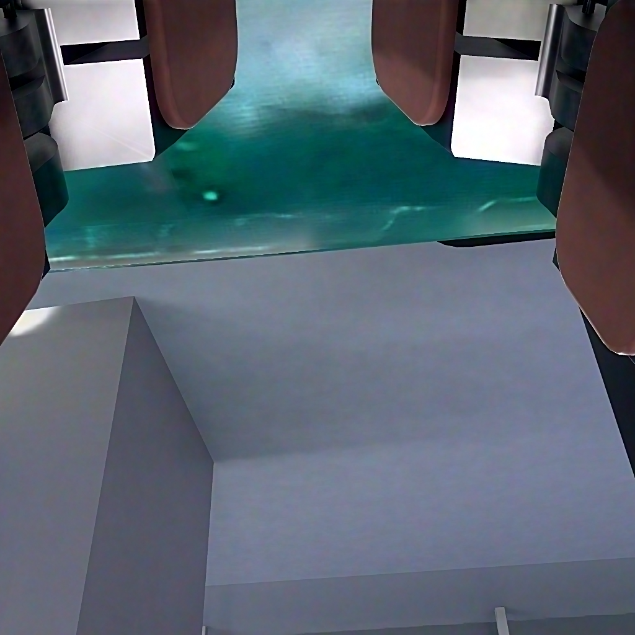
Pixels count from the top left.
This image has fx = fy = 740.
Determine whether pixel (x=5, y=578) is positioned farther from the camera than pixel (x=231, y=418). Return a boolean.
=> False
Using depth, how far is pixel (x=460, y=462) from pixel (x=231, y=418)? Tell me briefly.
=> The straight-line distance between pixel (x=460, y=462) and pixel (x=231, y=418) is 26.0 inches.
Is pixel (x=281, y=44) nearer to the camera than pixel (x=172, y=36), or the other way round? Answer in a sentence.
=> In the depth comparison of pixel (x=172, y=36) and pixel (x=281, y=44), the closer one is pixel (x=172, y=36).
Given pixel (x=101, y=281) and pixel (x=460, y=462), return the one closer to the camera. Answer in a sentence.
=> When pixel (x=101, y=281) and pixel (x=460, y=462) are compared by distance to the camera, the closer is pixel (x=101, y=281).
